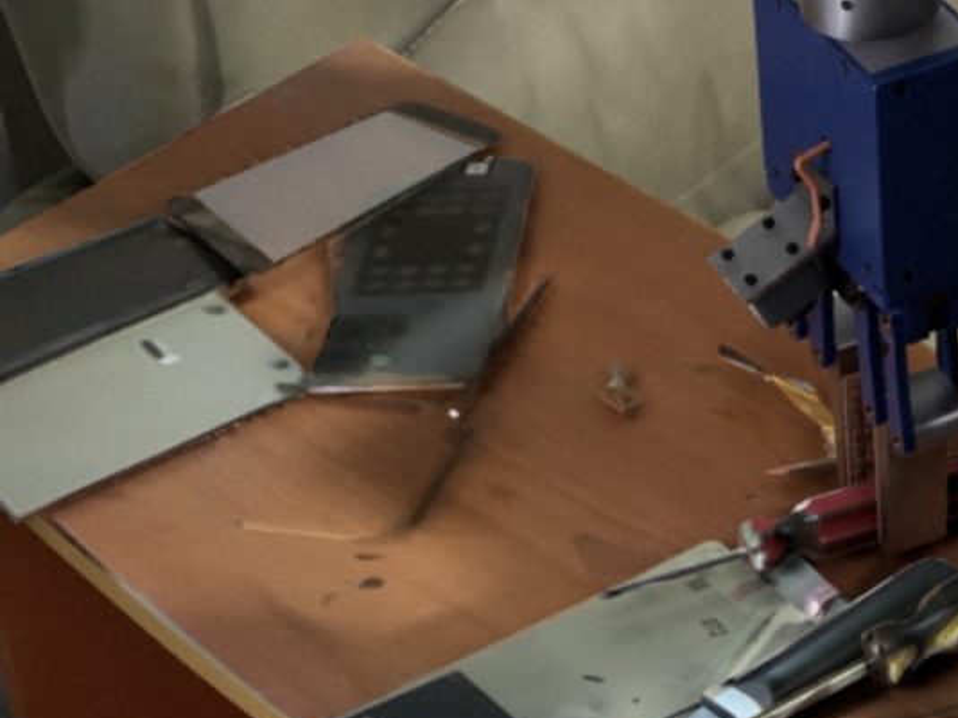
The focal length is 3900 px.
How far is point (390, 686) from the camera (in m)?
1.25
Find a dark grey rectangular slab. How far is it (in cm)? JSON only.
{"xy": [61, 304], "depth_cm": 142.6}
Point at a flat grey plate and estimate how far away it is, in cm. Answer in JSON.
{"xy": [49, 419], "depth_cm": 137.1}
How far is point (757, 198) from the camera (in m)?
2.14
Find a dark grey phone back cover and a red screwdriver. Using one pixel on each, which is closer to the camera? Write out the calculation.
Dark grey phone back cover: at (390, 277), depth ~ 142.3 cm
Red screwdriver: at (849, 528), depth ~ 126.7 cm
Comparison: 126.7 < 142.3
Answer: red screwdriver
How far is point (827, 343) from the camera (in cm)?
124.9
